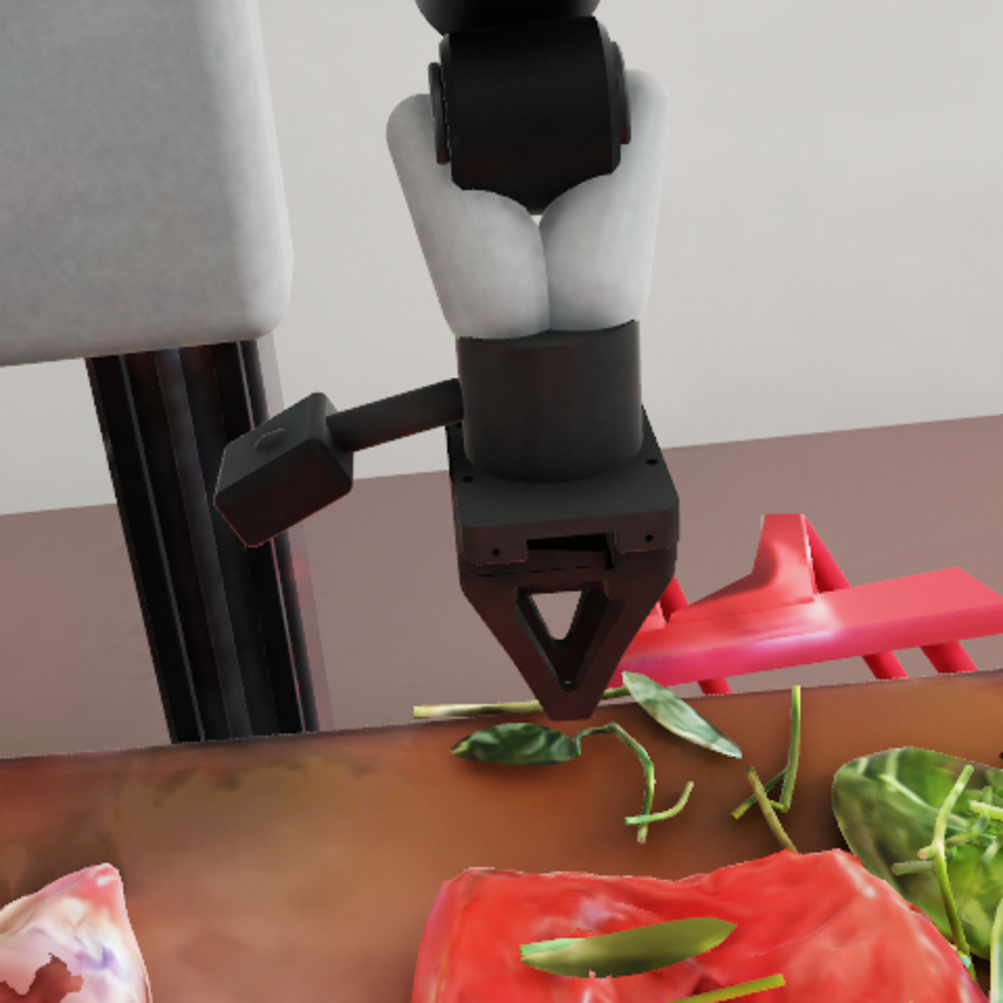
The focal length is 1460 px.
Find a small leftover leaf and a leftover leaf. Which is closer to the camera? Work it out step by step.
Small leftover leaf: pixel (615, 953), depth ≈ 45.3 cm
Leftover leaf: pixel (506, 751), depth ≈ 59.2 cm
Depths: 45.3 < 59.2
Answer: small leftover leaf
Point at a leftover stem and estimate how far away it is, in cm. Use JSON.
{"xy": [671, 713], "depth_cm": 60.7}
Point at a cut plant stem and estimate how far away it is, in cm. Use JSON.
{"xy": [776, 828], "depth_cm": 53.5}
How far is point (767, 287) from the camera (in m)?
2.147
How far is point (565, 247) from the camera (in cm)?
43.1
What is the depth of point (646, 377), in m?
2.220
